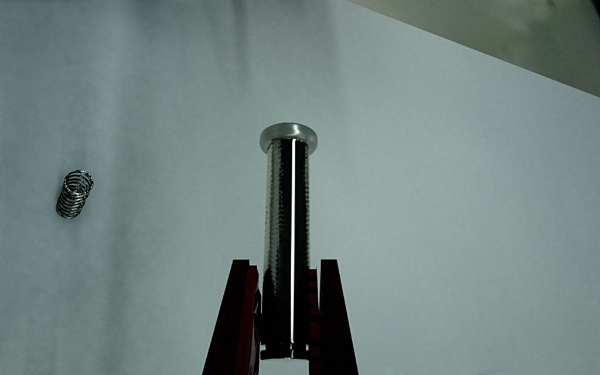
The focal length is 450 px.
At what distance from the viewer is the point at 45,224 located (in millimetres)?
298

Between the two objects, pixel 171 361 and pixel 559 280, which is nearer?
pixel 171 361

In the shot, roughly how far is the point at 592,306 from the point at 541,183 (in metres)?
0.186

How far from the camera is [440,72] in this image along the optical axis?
631 mm

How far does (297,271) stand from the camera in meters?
0.107

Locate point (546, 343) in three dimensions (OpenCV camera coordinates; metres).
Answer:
(0.298, 0.188, 0.543)

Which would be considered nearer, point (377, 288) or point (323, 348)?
point (323, 348)

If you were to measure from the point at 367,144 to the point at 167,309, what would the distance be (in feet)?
0.917

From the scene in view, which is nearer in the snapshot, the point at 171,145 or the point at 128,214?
the point at 128,214

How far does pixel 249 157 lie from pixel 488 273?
32.3 centimetres

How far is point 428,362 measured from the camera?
17.03 inches

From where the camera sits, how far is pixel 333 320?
9.3cm

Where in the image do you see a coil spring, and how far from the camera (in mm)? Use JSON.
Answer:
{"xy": [61, 197], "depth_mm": 284}

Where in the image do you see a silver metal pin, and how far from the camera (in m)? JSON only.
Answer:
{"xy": [293, 139], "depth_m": 0.121}

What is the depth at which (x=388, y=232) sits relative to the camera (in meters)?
0.466

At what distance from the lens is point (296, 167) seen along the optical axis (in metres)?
0.118

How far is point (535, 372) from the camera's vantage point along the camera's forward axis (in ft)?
1.683

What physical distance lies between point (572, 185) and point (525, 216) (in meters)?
0.176

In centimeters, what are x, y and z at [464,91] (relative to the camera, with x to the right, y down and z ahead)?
(23.9, -14.0, 65.0)
